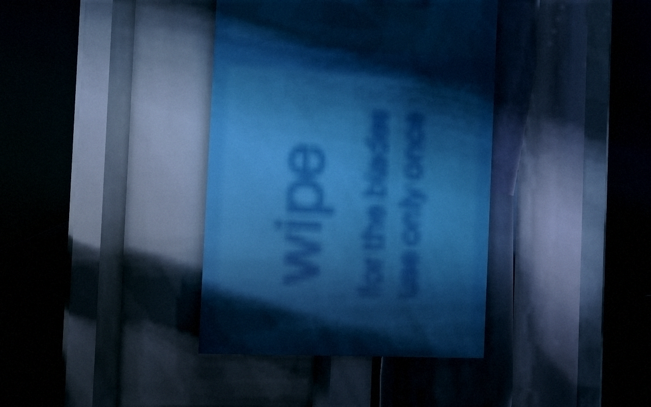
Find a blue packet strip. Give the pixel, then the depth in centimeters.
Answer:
(399, 152), 8.5 centimeters

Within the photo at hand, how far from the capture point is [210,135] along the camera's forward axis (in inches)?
3.23

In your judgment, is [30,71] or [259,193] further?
[30,71]

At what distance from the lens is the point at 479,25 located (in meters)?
0.087

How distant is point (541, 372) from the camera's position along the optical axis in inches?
3.88

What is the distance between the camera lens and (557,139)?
9.7cm

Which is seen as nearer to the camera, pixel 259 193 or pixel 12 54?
pixel 259 193

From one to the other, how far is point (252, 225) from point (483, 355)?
0.050 m

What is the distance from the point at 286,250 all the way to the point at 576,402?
2.43 inches

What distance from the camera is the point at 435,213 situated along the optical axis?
8.5 centimetres

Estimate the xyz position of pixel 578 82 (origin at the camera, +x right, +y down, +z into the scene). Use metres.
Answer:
(0.049, -0.024, 0.092)

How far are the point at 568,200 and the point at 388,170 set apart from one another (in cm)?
3.8

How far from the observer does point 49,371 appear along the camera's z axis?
0.256 feet

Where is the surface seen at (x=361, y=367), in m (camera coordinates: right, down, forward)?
(0.006, 0.029, 0.085)

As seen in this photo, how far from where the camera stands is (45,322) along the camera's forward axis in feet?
0.270

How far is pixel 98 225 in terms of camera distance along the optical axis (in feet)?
0.265
